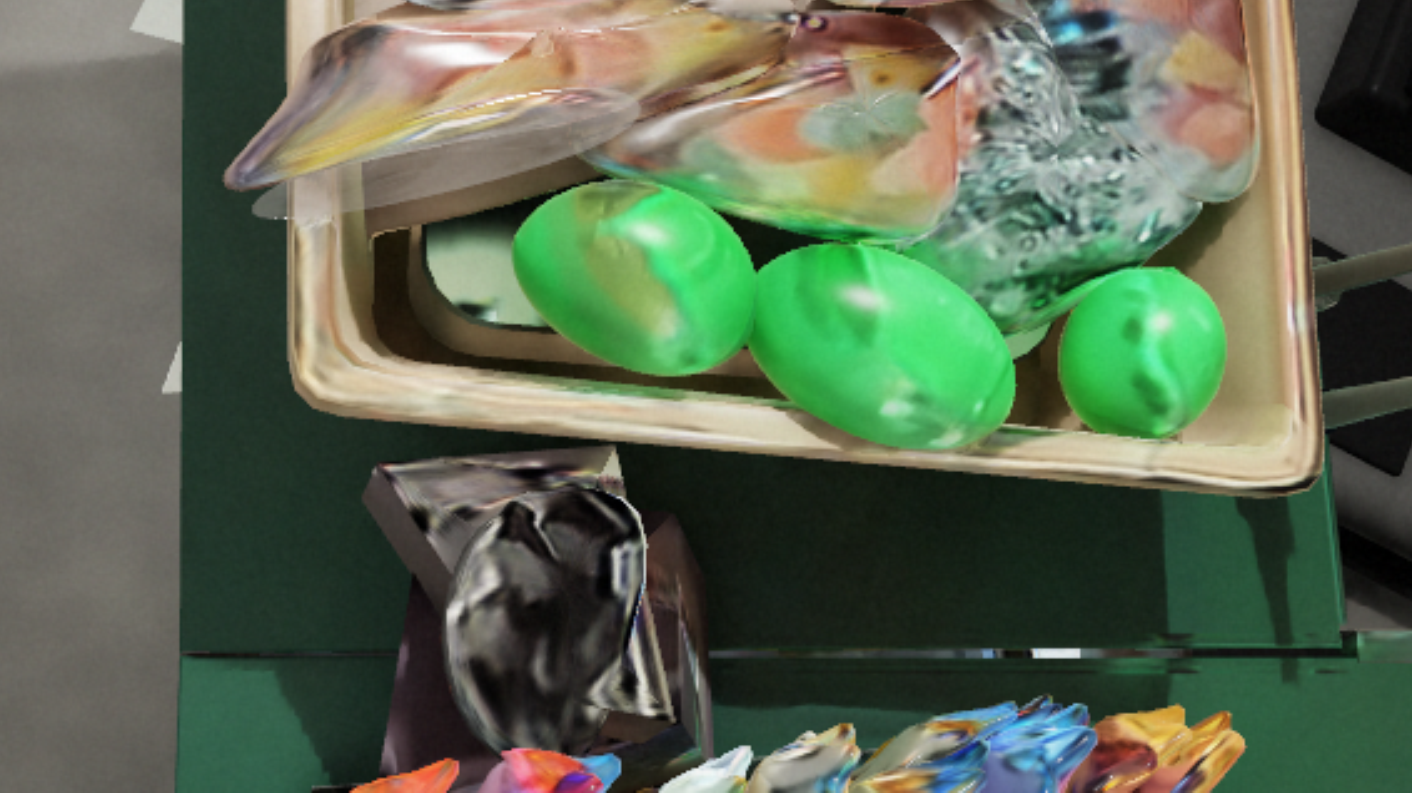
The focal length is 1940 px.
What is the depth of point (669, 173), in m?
0.45
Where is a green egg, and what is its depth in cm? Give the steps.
Pixel: (1138, 380)
Opposite edges: (1057, 354), (1226, 354)
Apparent size = 1226 - 1057 = 169 px
Actual size ≈ 4.0 cm
Depth = focal length × actual size / apparent size = 1940 × 4.0 / 169 = 45.9 cm
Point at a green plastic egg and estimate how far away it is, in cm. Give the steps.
Pixel: (659, 273)
Opposite edges: (516, 234), (755, 314)
Apparent size = √((755 - 516)² + (314 - 234)²) = 252 px
Actual size ≈ 5.7 cm
Depth = focal length × actual size / apparent size = 1940 × 5.7 / 252 = 43.9 cm
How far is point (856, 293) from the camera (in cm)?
44.1
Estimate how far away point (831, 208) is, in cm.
45.4
